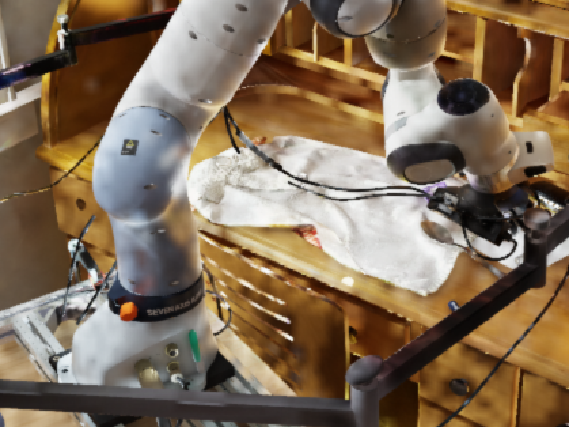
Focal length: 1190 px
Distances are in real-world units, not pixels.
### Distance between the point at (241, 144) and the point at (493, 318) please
0.7m.

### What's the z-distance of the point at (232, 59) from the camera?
1.4m.

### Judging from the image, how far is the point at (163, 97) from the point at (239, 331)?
0.7m.

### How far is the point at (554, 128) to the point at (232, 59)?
0.6m.

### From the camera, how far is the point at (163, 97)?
1.5m.

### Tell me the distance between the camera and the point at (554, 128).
1.8m.

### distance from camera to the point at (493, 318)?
1.8m.

